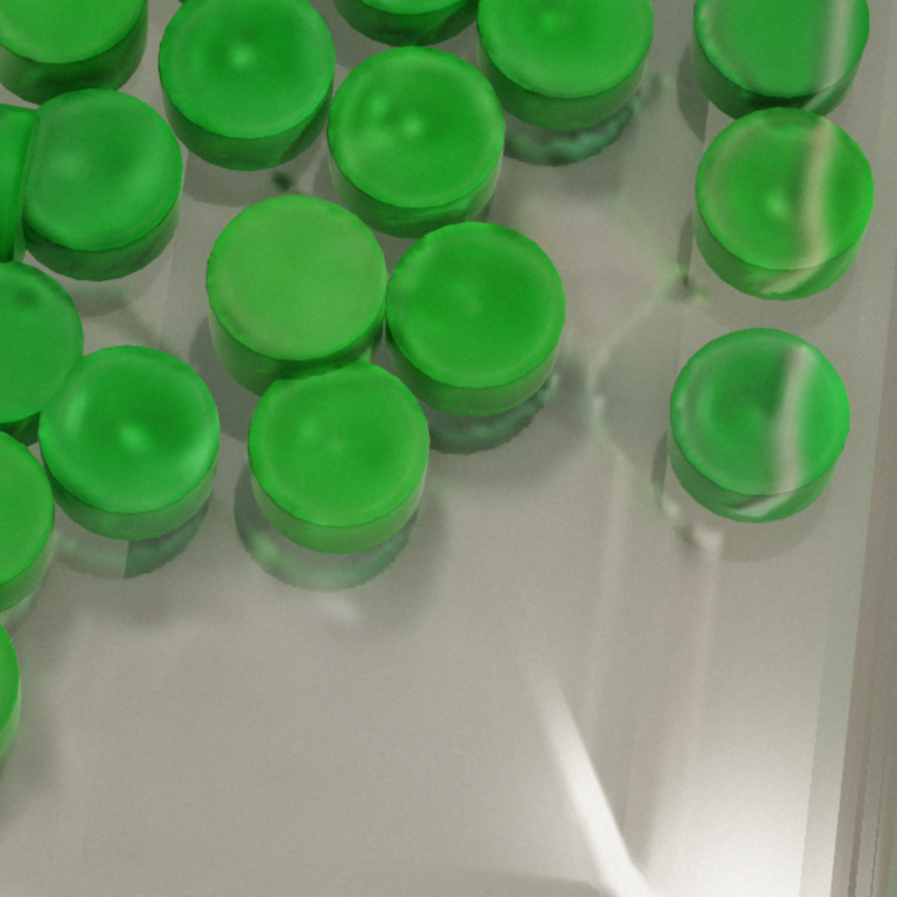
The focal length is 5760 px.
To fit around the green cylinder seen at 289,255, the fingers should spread 1.9 cm.
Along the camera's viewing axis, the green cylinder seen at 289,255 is 59.9 cm out.
